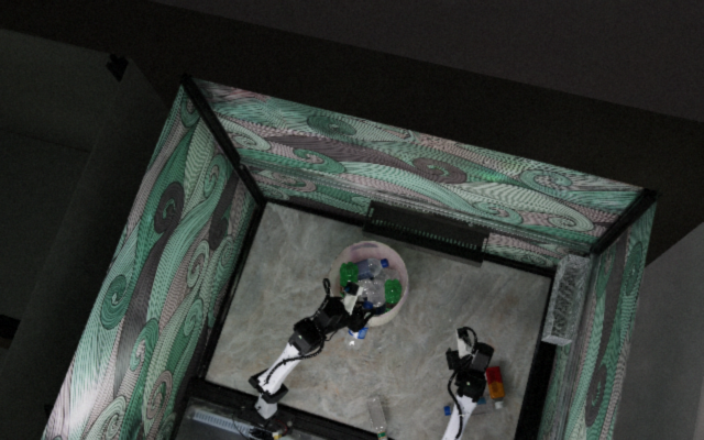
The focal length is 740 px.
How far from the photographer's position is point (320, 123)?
201.6cm

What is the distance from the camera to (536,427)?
2.568 meters

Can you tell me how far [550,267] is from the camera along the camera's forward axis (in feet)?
8.788

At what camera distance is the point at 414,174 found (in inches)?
85.80

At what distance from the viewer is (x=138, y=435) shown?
2.320 m

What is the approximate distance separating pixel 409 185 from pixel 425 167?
0.636ft

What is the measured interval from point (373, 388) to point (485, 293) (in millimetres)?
529

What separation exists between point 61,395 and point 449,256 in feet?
3.952

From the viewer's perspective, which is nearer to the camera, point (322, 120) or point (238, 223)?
point (322, 120)

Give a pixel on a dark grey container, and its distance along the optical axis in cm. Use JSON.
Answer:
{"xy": [475, 260], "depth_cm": 235.4}

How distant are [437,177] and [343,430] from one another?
0.997m

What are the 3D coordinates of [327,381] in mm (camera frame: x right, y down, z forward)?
(-88, 573, 2622)

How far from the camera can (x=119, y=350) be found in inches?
79.51

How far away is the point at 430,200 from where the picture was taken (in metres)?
2.375

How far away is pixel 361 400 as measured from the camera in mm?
2592

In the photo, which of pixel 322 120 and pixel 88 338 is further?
pixel 322 120

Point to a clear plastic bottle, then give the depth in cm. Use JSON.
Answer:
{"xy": [375, 404], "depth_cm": 253.5}

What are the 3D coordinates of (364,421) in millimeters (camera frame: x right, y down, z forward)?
(44, 703, 2570)

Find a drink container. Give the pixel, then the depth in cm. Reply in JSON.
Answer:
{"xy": [494, 392], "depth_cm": 251.5}

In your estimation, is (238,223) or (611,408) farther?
(238,223)
